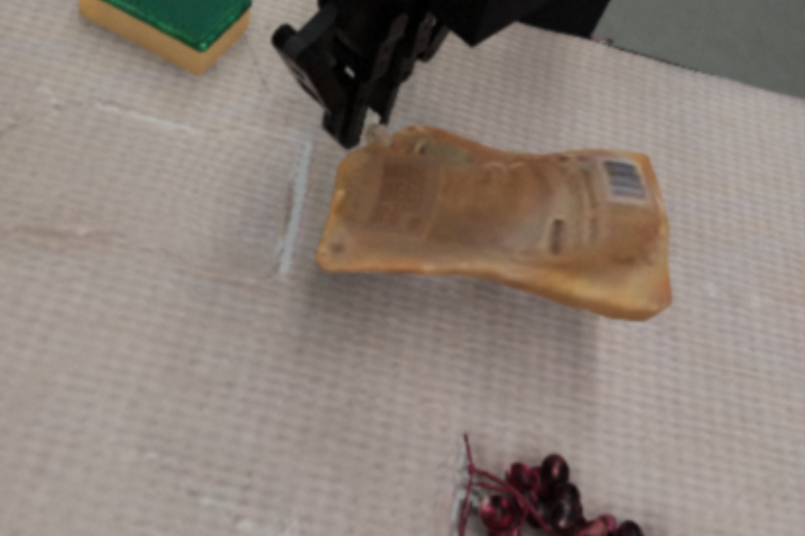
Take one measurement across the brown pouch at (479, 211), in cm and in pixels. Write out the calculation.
Physical span ≈ 18.6 cm
Opposite edges: (335, 188), (669, 242)
Span in pixels = √((669 - 335)² + (242 - 188)²) = 338 px
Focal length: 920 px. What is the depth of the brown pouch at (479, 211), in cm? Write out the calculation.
Distance from the camera = focal length × physical span / span in pixels = 920 × 18.6 / 338 = 50.6 cm
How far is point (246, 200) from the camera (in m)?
0.60
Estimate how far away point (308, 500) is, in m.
0.50
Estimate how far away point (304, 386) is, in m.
0.54
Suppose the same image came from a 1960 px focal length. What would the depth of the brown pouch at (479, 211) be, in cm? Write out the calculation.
Distance from the camera = focal length × physical span / span in pixels = 1960 × 18.6 / 338 = 107.9 cm
